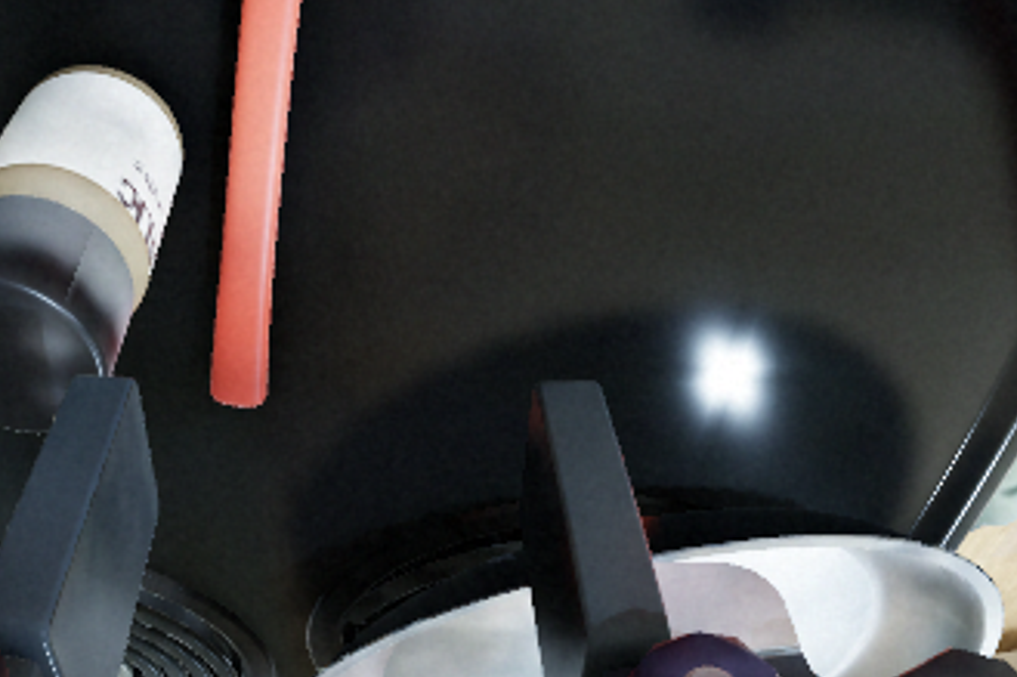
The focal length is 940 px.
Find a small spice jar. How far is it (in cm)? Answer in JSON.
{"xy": [100, 162], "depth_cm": 18.7}
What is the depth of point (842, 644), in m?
0.362
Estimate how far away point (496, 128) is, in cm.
23.3
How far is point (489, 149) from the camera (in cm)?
23.7
